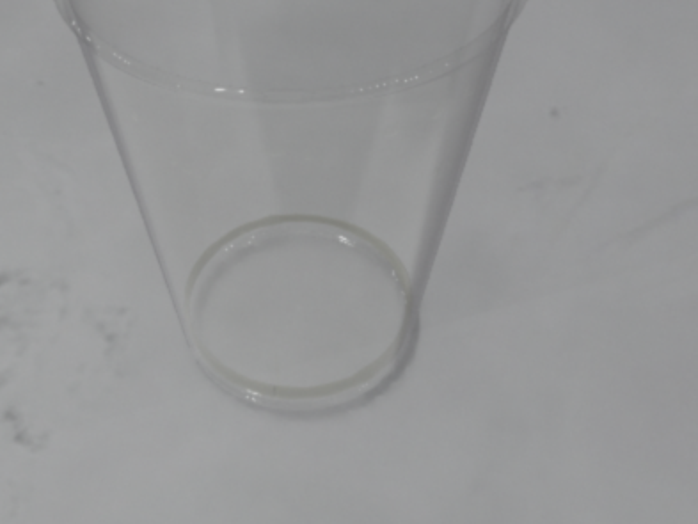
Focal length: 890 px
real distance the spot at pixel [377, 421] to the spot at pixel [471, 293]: 4.3cm.
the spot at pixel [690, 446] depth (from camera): 19.3cm.
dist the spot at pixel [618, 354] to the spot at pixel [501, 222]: 4.6cm.
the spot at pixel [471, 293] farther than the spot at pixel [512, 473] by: 3.1cm.
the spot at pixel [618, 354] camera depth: 20.8cm.
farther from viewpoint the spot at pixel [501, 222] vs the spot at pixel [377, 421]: The spot at pixel [501, 222].
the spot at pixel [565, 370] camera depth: 20.4cm.
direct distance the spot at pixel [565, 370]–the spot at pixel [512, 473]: 3.0cm.
